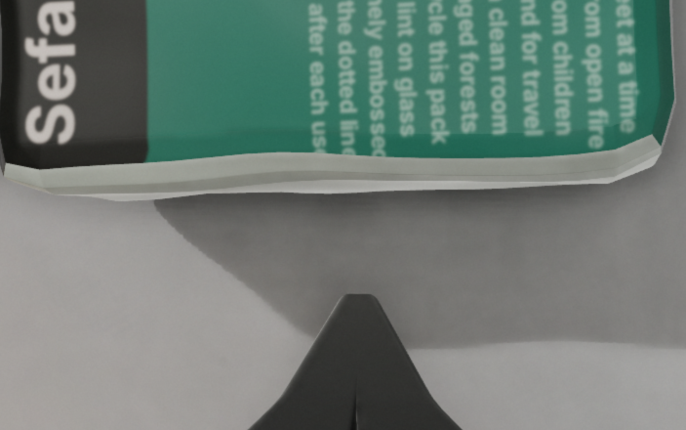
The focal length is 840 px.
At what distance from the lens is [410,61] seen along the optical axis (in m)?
0.110

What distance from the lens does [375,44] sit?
11.1cm

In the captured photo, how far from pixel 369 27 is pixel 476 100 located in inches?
0.68

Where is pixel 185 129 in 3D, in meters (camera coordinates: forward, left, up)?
(0.116, 0.022, 0.012)

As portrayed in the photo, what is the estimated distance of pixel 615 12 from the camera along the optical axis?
4.16 inches

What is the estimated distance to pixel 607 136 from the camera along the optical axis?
10.6 cm

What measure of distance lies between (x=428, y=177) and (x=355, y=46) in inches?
0.80

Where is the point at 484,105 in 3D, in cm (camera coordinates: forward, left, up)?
(10.8, -1.8, 1.4)

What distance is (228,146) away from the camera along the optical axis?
0.116 meters

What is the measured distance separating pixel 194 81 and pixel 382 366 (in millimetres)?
50

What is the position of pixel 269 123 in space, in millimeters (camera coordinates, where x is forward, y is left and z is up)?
(114, 10, 12)

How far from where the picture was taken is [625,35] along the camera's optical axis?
4.15 inches

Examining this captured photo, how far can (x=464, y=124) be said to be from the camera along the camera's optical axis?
109 mm

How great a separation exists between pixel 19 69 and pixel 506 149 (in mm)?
70

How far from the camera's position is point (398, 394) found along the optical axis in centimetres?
8.3

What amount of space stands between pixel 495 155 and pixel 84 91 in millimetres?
58

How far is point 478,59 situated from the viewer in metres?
0.108
